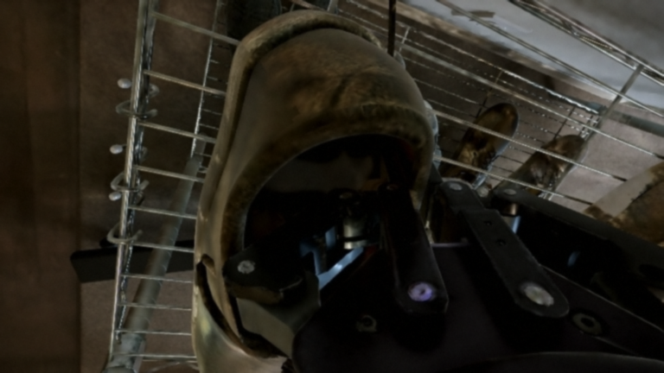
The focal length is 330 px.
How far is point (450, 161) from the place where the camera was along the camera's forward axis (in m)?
0.249

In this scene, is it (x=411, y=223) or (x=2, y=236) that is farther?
(x=2, y=236)

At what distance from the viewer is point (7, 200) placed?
75.9 cm

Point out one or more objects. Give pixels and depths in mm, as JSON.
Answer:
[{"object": "wire shoe rack", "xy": [128, 358], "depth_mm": 284}, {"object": "metal hook", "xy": [114, 185], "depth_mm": 203}]

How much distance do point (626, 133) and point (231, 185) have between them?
1382 millimetres

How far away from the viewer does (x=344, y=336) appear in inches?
2.87

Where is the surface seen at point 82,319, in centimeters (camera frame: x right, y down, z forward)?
(-73.5, 39.4, 95.9)

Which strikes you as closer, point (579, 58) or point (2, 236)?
point (579, 58)

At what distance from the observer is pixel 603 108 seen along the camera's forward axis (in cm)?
78.8

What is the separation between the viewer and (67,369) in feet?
3.443

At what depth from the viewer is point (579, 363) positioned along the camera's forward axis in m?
0.039

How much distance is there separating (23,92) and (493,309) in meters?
0.917

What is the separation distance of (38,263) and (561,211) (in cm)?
114.2

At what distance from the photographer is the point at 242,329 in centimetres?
9.8

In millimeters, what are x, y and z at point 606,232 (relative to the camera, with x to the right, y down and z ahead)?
(82, 14, 98)

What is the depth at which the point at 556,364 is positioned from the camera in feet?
0.129

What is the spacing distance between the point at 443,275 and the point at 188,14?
0.747 meters

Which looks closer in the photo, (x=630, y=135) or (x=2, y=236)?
(x=2, y=236)
